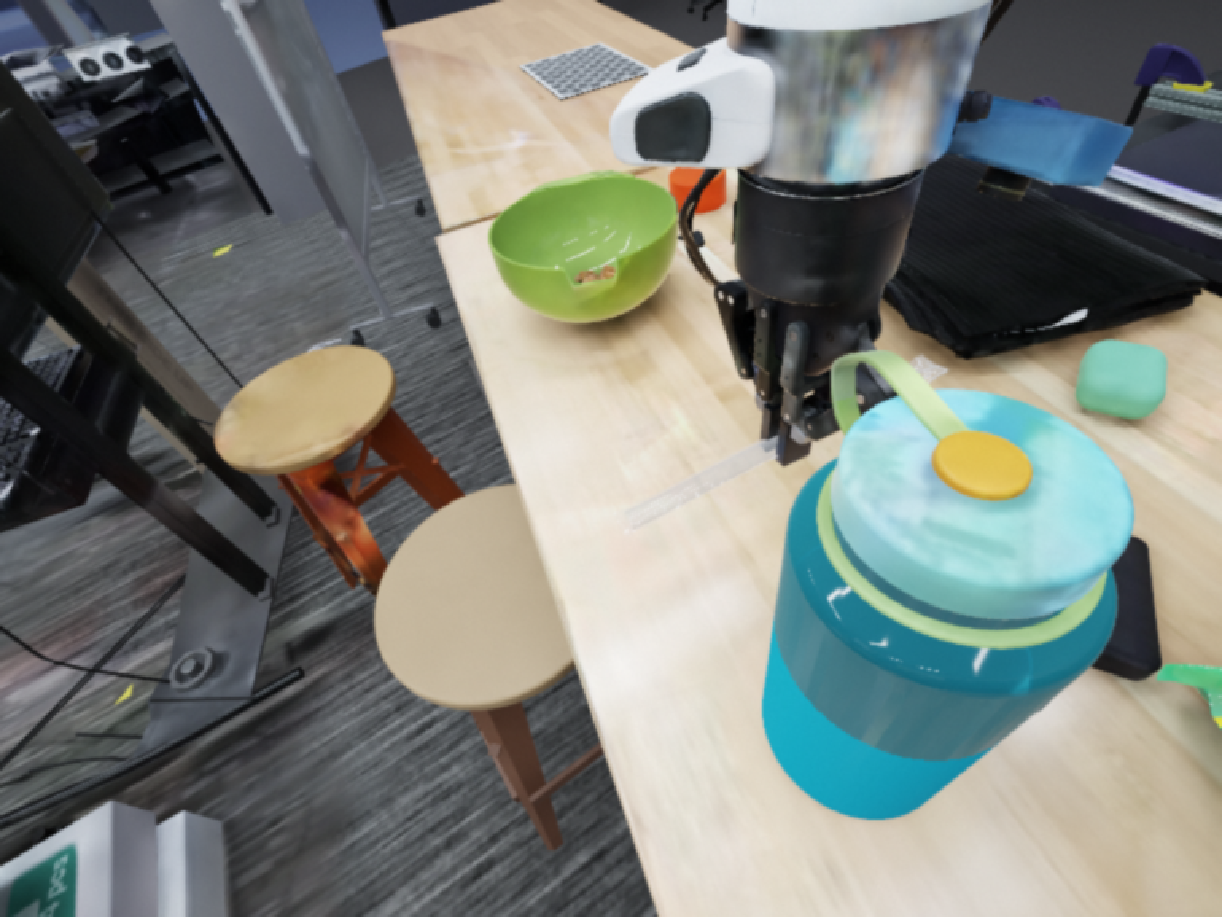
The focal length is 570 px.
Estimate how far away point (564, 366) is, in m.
0.55
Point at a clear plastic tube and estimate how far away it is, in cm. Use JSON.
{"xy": [646, 513], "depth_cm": 33.7}
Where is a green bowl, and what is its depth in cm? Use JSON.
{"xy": [605, 214], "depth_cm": 63.2}
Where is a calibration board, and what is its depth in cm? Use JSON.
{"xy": [591, 59], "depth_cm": 122.5}
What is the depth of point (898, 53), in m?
0.18
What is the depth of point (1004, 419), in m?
0.16
